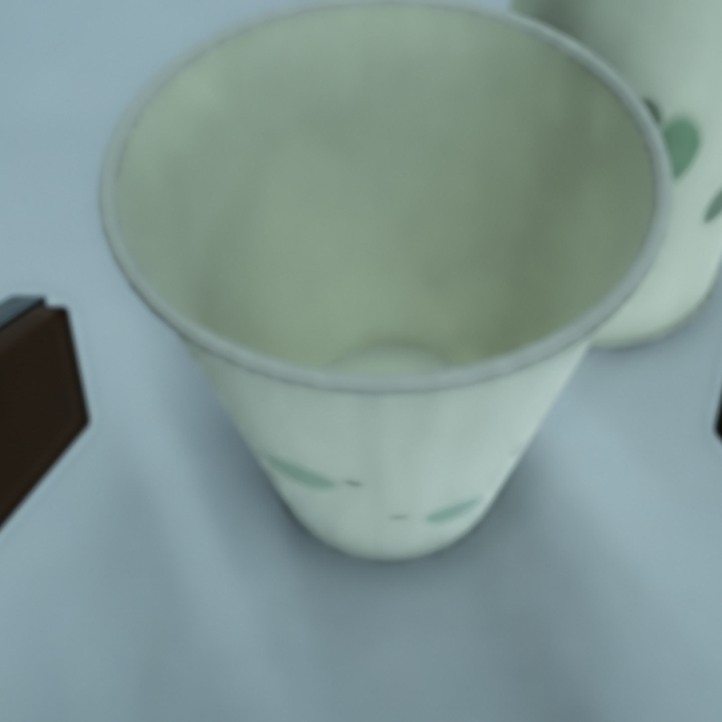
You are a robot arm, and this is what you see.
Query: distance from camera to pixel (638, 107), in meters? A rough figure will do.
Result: 0.10
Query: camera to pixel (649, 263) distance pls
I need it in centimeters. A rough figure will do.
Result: 9
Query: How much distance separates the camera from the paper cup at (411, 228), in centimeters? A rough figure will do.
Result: 15
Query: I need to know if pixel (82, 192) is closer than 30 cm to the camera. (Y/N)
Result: Y
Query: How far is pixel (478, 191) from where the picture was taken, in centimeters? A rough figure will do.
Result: 14
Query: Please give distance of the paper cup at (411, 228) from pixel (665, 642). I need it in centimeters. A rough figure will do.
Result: 10
